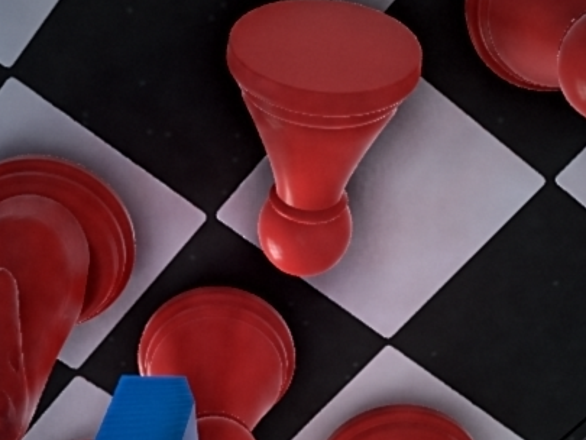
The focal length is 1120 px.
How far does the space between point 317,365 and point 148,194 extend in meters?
0.024

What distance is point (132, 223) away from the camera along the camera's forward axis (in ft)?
0.336

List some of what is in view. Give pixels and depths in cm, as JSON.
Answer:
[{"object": "red knight", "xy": [71, 246], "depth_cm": 9.2}]

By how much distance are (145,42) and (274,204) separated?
1.7 centimetres

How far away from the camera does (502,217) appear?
10.4 cm

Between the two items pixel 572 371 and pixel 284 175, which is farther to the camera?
pixel 572 371

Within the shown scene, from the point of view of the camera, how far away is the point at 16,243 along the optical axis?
0.284 feet

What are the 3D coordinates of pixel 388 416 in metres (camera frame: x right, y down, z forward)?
(0.009, 0.019, 0.110)

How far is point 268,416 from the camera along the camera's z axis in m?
0.112

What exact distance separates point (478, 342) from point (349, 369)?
0.50 inches

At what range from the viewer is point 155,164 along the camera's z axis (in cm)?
10.0

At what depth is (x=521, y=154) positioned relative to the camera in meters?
0.101

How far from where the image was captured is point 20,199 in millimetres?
93

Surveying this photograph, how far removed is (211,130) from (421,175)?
19 millimetres

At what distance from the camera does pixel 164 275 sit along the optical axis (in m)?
0.105

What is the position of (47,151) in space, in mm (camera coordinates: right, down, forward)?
(-22, -6, 99)
